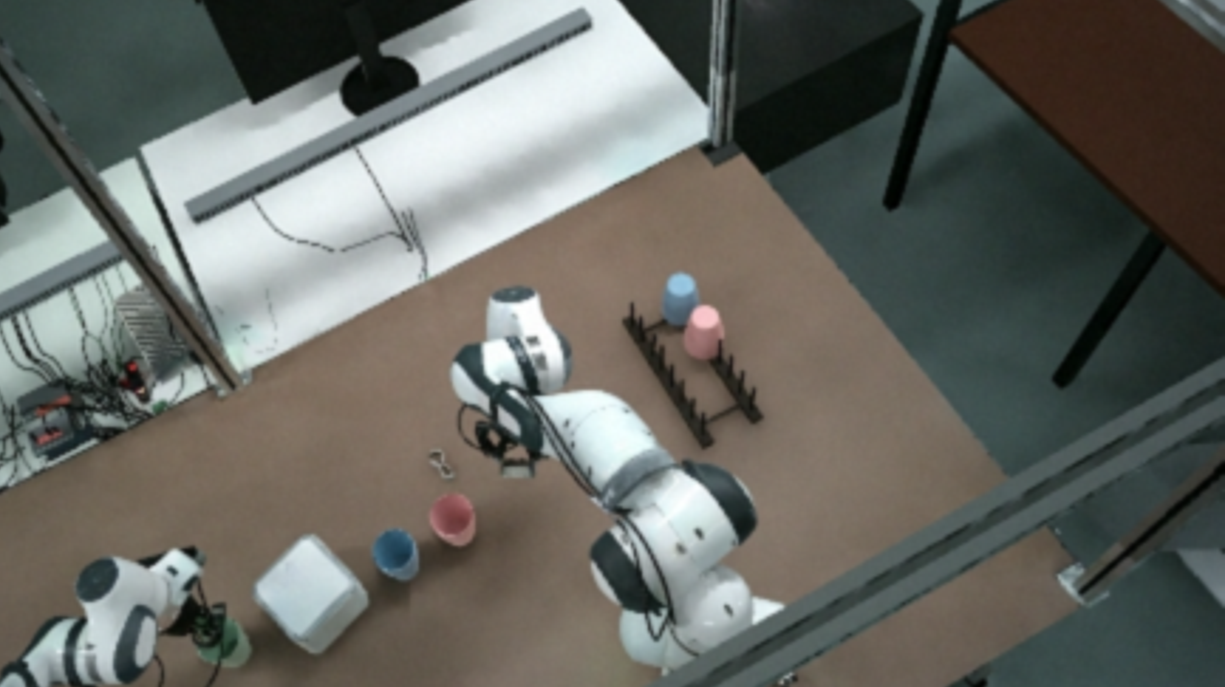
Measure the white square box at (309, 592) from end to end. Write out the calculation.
Real size ≈ 17.2 cm
Opposite edges: (277, 560), (344, 627)
Apparent size = √((344 - 277)² + (627 - 560)²) = 95 px
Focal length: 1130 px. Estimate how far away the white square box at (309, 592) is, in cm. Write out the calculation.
Distance = focal length · real size / apparent size = 1130 · 17.2 / 95 = 204.6 cm
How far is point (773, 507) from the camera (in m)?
2.106
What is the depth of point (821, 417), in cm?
218.5
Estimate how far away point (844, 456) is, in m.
2.139
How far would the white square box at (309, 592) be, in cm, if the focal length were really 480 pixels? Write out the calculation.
Distance = focal length · real size / apparent size = 480 · 17.2 / 95 = 86.9 cm
